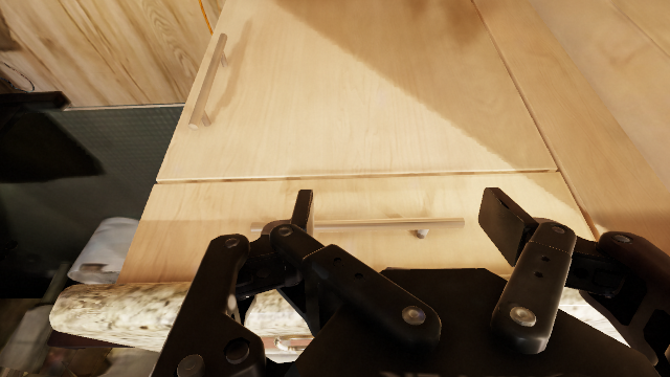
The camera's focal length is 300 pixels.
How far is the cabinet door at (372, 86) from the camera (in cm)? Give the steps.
Physical size ≈ 46.3 cm
Edges: (189, 92), (512, 82)
Apparent size = sqrt((512 - 189)^2 + (92 - 82)^2) = 323 px
Distance = focal length * physical size / apparent size = 300 * 46.3 / 323 = 43.0 cm
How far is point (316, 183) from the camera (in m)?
0.347
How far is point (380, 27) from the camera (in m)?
0.522
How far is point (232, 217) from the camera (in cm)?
32.7
